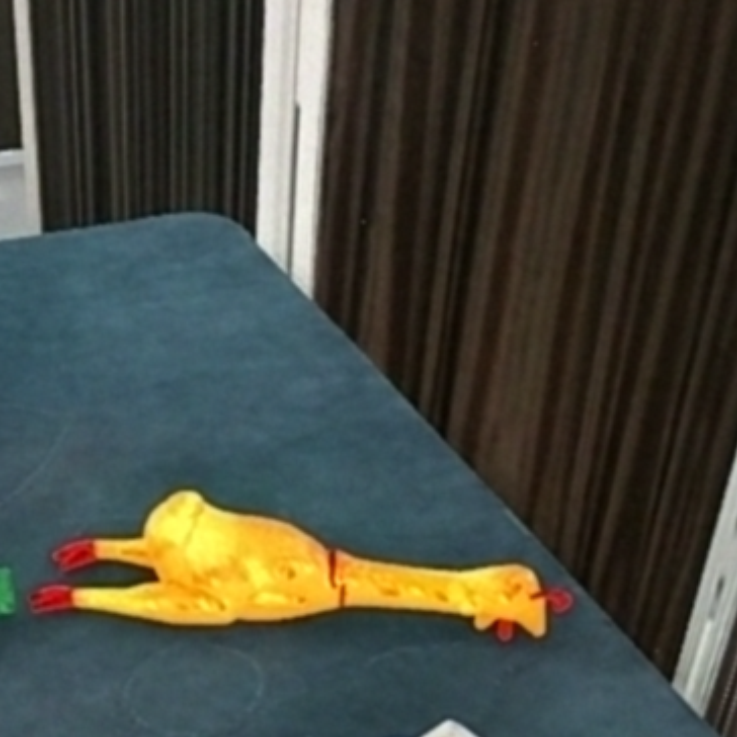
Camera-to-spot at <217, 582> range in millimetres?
901
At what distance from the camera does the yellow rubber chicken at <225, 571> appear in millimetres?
901
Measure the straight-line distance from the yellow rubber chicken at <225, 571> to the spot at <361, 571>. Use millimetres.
88
